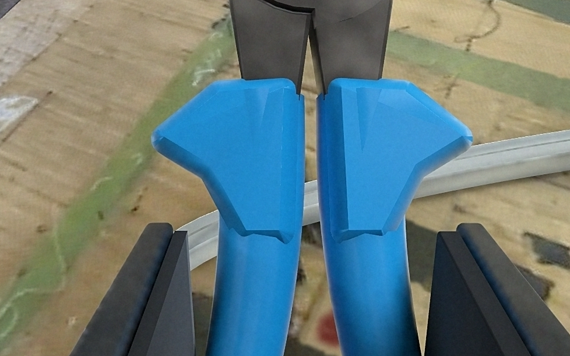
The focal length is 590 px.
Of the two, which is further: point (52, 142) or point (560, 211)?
point (52, 142)

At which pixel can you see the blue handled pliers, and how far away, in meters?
(348, 16), 0.097 meters

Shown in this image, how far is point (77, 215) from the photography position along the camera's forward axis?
0.21 metres

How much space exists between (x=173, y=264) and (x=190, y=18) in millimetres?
208

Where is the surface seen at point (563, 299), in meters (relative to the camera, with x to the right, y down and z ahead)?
(0.087, 0.038, 0.183)

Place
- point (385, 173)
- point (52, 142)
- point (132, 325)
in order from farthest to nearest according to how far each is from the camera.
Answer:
point (52, 142), point (385, 173), point (132, 325)

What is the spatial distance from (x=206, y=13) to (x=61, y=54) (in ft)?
0.22

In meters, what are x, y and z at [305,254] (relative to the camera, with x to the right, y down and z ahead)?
(0.007, 0.026, 0.198)

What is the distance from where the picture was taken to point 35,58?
26.2cm

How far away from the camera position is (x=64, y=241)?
20.8cm

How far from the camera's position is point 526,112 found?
22.5cm

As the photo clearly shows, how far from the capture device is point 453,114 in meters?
0.23

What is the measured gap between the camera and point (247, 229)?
0.299 ft

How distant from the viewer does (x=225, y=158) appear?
0.09 m

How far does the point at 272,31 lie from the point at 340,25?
0.01m

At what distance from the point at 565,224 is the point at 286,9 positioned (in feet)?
0.47

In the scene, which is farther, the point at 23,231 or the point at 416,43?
the point at 416,43

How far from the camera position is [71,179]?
0.22 metres
